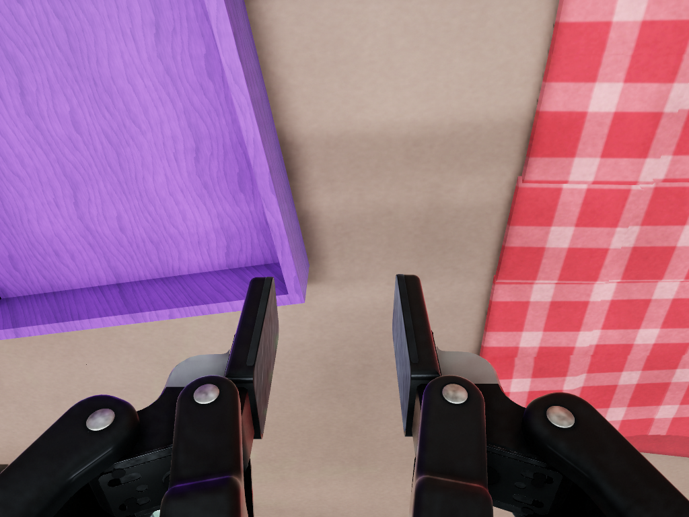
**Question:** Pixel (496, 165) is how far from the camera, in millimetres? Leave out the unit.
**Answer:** 283

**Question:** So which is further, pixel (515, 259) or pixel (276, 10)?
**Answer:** pixel (515, 259)

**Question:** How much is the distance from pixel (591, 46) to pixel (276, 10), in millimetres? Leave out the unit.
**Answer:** 155

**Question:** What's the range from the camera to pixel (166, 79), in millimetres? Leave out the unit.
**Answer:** 254

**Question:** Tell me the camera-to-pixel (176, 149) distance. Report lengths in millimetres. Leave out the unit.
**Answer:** 275

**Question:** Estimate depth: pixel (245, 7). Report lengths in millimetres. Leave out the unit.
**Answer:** 237

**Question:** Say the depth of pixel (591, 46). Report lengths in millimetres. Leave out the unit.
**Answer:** 243

